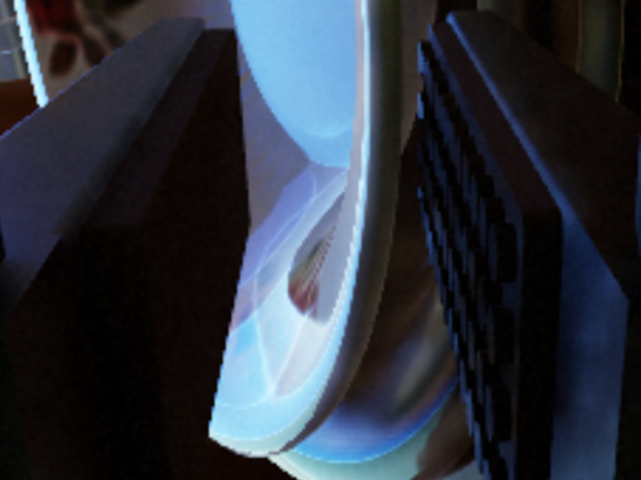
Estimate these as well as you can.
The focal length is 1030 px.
Pixel (15, 427) has a depth from the camera of 4.0 cm.
The distance between the lens and pixel (385, 213) is 13.0 cm.
Measured from the camera, pixel (334, 162) is 22.1 cm away.
From the lens, pixel (221, 43) is about 9.1 cm away.
